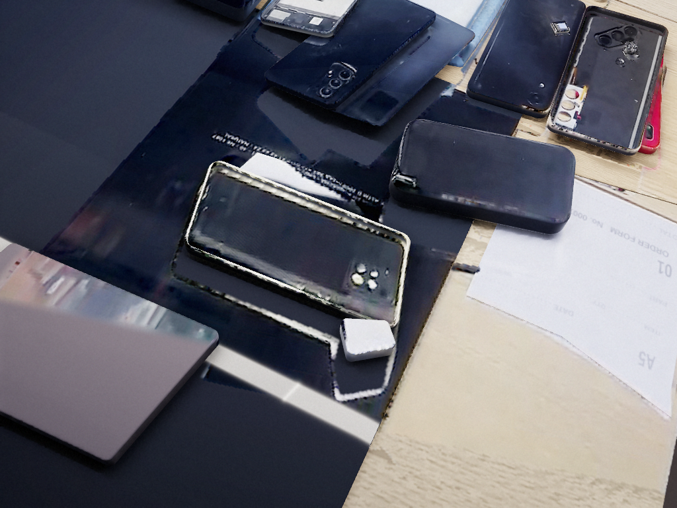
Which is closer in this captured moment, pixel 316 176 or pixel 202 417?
pixel 202 417

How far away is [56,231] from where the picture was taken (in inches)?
21.50

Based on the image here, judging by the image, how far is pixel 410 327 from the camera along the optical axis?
0.527m

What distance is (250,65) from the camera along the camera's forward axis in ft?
2.133

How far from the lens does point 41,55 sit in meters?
0.636

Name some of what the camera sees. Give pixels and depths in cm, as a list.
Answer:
- dark phone [334,77]: 61.2 cm
- black phone case [621,100]: 64.8 cm
- white block [381,343]: 50.3 cm

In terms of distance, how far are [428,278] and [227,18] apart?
32.1cm

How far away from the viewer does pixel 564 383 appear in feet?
1.699

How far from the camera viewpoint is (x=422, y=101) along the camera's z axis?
64.3 centimetres

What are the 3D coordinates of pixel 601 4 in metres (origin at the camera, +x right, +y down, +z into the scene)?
(0.267, -0.253, 0.737)

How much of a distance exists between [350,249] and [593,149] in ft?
0.809

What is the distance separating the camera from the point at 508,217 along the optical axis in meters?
0.567

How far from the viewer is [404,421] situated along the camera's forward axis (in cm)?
49.5

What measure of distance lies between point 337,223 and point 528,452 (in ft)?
0.701

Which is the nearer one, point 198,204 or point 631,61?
point 198,204

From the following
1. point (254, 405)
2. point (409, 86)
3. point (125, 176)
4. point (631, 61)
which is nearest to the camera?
point (254, 405)

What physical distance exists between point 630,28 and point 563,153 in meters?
0.192

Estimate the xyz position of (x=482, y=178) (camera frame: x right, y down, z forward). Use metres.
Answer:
(0.114, -0.060, 0.577)
